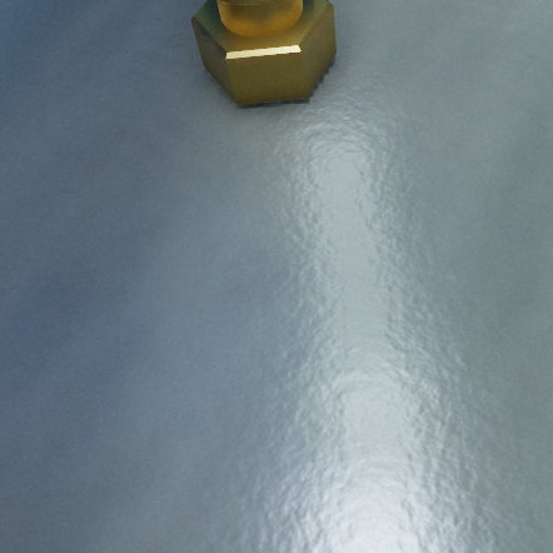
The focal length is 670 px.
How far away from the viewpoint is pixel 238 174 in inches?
5.88

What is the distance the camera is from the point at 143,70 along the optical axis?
170 millimetres

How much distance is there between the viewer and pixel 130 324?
0.13 metres

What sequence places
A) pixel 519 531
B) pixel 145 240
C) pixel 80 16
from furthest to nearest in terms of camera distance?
pixel 80 16 > pixel 145 240 > pixel 519 531

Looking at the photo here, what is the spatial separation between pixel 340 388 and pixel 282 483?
0.02 meters

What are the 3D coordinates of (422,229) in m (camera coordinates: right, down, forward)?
(0.030, -0.010, 0.136)

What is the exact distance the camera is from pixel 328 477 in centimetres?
11.4

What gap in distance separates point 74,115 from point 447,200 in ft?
0.30

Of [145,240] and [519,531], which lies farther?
[145,240]

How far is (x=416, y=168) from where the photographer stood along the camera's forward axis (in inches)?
5.68

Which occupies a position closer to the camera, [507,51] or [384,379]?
[384,379]

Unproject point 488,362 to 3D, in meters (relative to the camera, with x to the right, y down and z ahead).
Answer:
(0.038, 0.016, 0.120)

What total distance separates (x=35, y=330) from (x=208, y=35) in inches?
2.87

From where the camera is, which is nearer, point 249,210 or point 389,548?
point 389,548

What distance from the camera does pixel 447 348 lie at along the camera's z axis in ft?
0.40

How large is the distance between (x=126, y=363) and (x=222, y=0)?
75 mm

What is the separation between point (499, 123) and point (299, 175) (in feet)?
0.15

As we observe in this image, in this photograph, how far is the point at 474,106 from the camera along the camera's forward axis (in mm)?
151

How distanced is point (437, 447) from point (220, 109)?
92 mm

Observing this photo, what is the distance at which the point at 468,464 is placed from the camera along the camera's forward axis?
0.368ft

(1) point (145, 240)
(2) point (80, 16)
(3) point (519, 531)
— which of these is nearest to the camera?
(3) point (519, 531)

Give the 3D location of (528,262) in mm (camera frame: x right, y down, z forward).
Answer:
(50, -3, 129)

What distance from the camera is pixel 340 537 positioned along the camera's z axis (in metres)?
0.11
